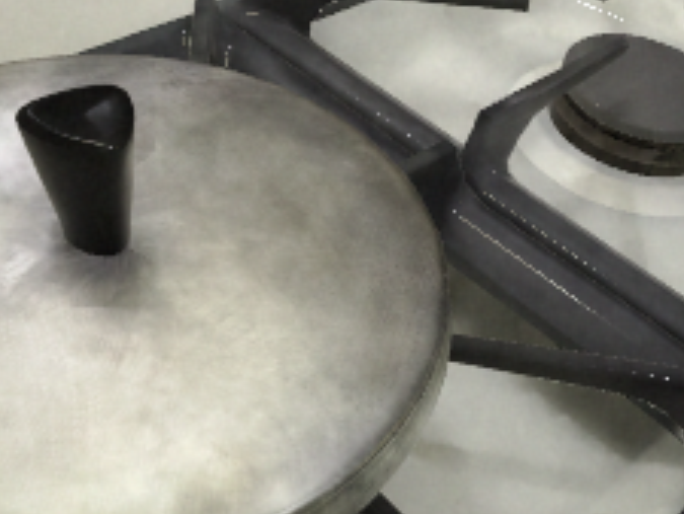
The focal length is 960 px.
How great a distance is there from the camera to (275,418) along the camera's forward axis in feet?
0.592

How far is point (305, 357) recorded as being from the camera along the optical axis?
191mm

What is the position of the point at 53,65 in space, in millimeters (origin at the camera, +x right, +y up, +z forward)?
(-75, 51, 255)

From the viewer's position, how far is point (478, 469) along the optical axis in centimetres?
27.1

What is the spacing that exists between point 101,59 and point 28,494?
133 millimetres

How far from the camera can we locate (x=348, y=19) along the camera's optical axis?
0.400 m

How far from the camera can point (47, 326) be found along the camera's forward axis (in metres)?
0.189

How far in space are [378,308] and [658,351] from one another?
10.0 cm

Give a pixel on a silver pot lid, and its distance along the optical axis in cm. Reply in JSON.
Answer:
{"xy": [226, 342], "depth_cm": 19.1}

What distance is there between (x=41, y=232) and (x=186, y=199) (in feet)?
0.105

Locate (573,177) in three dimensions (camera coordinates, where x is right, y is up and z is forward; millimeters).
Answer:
(89, 30, 360)

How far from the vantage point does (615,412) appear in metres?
0.292

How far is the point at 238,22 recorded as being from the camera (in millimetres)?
364

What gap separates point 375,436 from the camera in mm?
183
